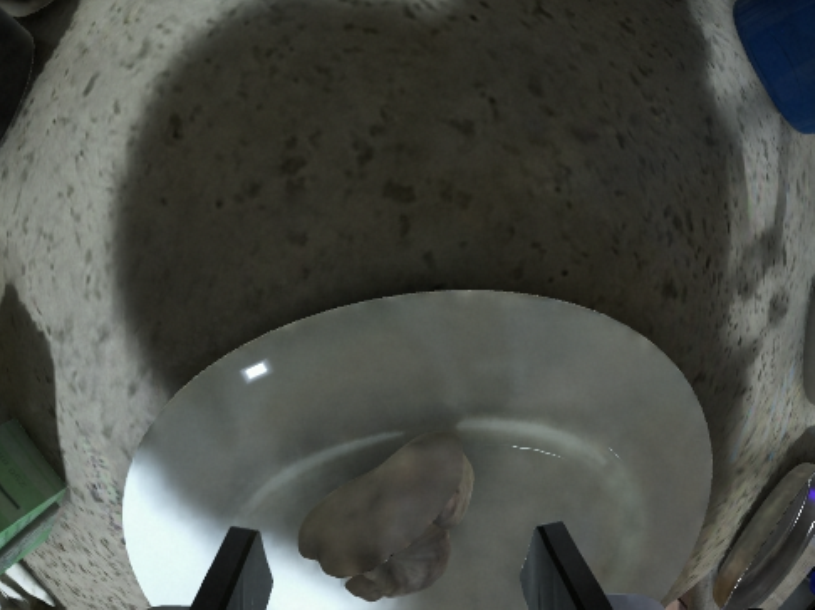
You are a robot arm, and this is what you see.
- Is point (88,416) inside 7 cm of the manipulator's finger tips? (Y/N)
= N.
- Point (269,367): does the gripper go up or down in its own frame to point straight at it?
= up
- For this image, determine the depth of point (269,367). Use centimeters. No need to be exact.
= 8
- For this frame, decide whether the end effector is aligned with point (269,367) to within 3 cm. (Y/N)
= N.
